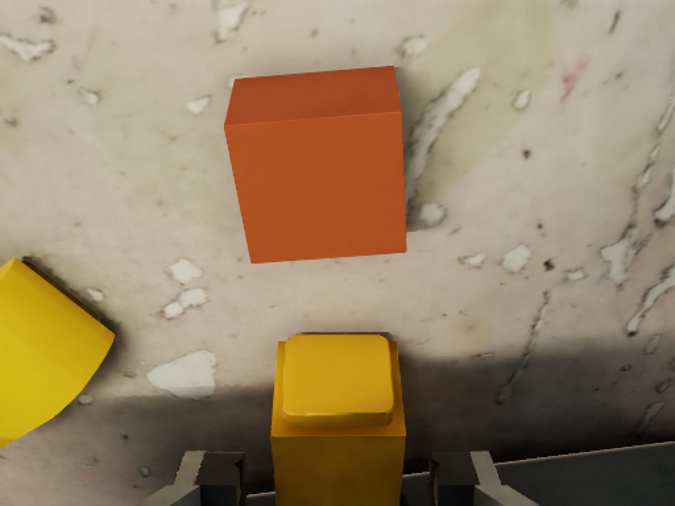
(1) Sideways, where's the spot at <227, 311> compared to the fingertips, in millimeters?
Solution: 28mm to the left.
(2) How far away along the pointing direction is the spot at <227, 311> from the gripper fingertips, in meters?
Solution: 0.013m.
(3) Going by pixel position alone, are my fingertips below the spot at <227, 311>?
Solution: Yes.
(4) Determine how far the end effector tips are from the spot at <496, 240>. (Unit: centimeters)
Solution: 7.1cm.
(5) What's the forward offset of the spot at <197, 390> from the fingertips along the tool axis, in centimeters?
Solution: 2.4cm.
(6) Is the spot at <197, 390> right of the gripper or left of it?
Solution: Left.
